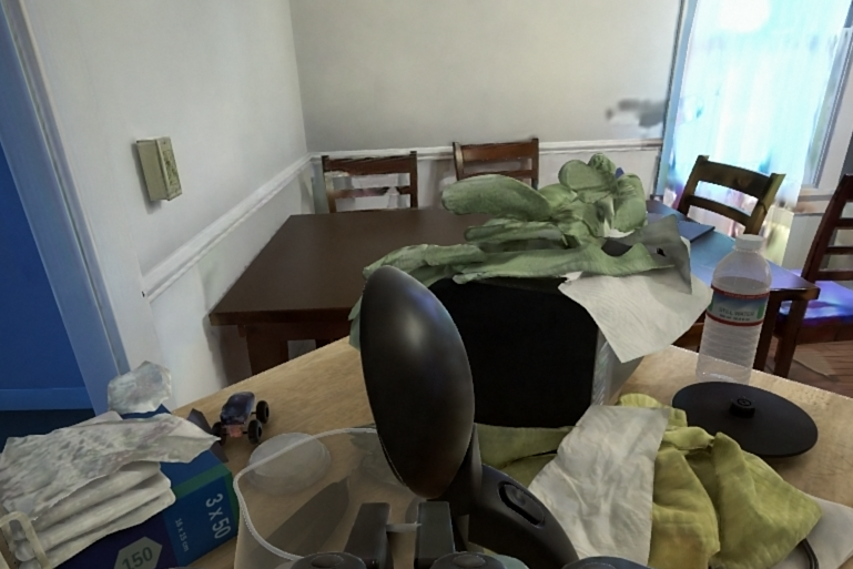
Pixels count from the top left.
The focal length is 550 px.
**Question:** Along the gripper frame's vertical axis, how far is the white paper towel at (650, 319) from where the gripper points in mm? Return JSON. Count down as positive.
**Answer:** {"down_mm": -75}

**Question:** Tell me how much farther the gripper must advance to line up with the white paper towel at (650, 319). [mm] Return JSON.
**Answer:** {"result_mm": 379}

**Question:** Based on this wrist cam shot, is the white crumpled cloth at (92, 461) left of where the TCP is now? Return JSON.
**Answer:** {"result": true}

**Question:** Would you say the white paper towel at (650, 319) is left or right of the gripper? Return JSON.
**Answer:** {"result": "right"}

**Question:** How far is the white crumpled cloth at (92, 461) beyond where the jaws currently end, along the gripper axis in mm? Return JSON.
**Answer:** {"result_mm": 301}

